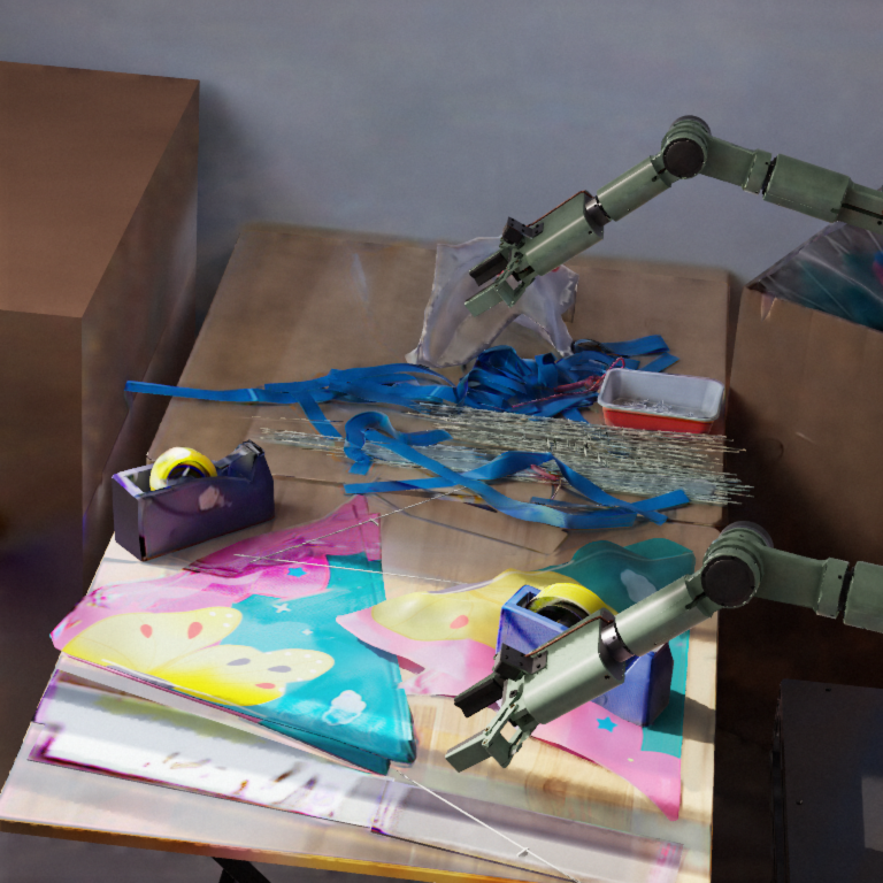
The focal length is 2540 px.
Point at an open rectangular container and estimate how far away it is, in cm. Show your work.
Pixel: (696, 400)
Opposite edges: (598, 395), (720, 408)
Apparent size = √((720 − 598)² + (408 − 395)²) = 123 px
Real size ≈ 17.1 cm
Depth = focal length × real size / apparent size = 2540 × 17.1 / 123 = 353.1 cm
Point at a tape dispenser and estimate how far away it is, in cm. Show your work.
Pixel: (222, 498)
Opposite edges: (113, 521), (273, 478)
Apparent size = √((273 − 113)² + (521 − 478)²) = 166 px
Real size ≈ 21.5 cm
Depth = focal length × real size / apparent size = 2540 × 21.5 / 166 = 329.0 cm
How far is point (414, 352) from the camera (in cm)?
366.0
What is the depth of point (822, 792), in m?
3.106
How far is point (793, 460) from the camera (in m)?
3.582
